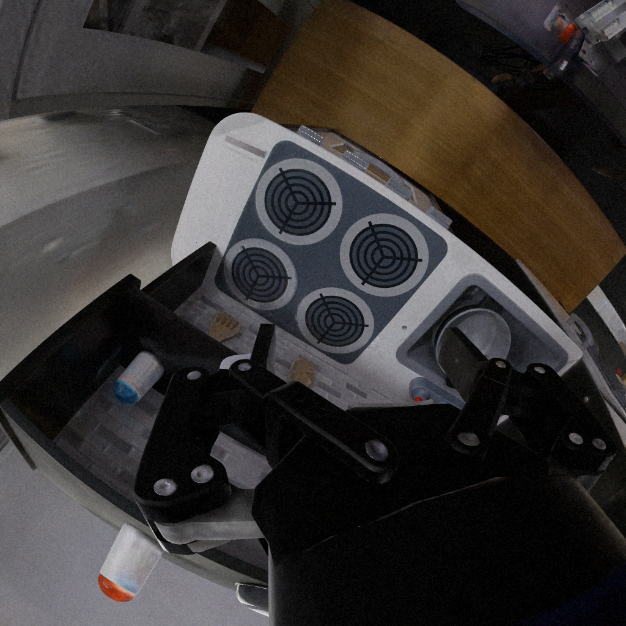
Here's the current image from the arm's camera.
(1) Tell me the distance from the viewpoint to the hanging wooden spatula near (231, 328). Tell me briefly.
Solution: Maybe 18.5 inches.
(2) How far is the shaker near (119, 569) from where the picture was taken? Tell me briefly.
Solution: Its depth is about 5.5 inches.
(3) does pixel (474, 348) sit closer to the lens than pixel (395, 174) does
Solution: yes
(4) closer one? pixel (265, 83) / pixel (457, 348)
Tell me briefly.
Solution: I'd say pixel (457, 348).
